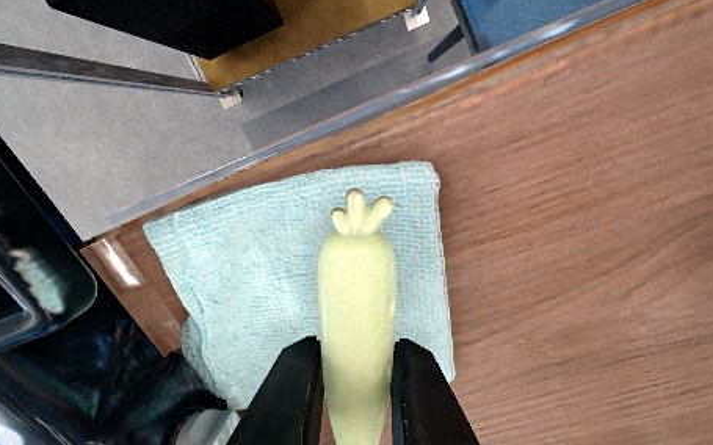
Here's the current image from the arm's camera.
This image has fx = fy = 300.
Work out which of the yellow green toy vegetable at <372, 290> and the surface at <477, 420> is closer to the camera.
The yellow green toy vegetable at <372, 290>.
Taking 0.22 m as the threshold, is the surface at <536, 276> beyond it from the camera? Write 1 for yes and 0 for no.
0
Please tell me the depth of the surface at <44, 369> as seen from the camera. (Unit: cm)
10.1 cm from the camera.
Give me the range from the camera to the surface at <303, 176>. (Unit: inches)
Approximately 4.2 in.
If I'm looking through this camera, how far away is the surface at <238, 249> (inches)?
It's 4.5 in away.
